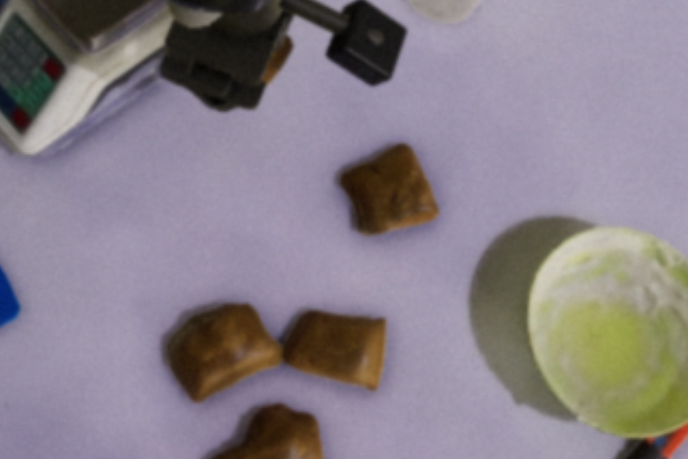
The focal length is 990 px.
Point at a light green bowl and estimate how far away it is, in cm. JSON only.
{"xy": [648, 331], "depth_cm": 80.8}
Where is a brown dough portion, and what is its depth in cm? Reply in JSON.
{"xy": [262, 451], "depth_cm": 70.7}
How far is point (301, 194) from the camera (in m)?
0.820
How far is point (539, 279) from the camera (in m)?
0.770
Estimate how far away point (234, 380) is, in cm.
73.6
